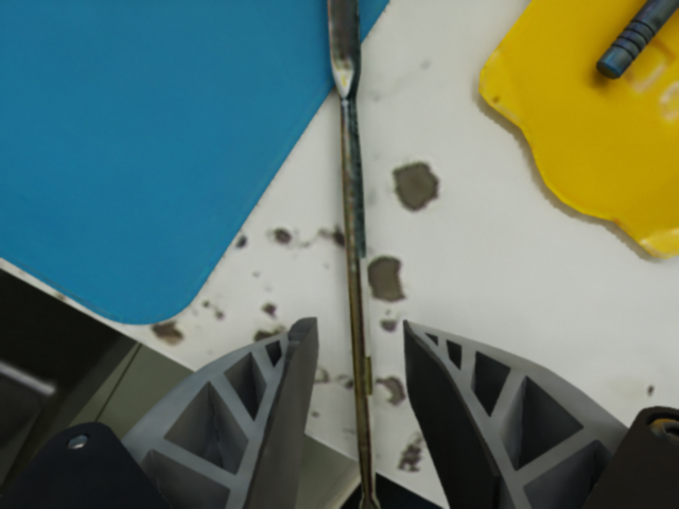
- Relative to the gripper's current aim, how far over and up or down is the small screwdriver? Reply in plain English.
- The horizontal and vertical correction to target the small screwdriver is 56 mm to the right and 72 mm up.
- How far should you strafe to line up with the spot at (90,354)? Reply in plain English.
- Relative to the jaws, the side-to-side position of the spot at (90,354) is 210 mm to the left.
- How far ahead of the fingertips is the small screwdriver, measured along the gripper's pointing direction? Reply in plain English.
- Only counting the approach direction, the small screwdriver is forward of the fingertip plane by 9 mm.
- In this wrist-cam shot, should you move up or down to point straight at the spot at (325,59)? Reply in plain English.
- As shown by the wrist cam, the gripper reaches the spot at (325,59) in aim by moving up.
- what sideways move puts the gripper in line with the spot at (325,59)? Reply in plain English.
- I need to move sideways to line up with the spot at (325,59), and the move is 9 mm to the left.
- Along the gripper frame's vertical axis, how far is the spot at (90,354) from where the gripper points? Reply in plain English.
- The up/down move of the end effector in its own frame that lines it up with the spot at (90,354) is 144 mm down.
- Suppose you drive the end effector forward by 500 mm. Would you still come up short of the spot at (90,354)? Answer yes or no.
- no
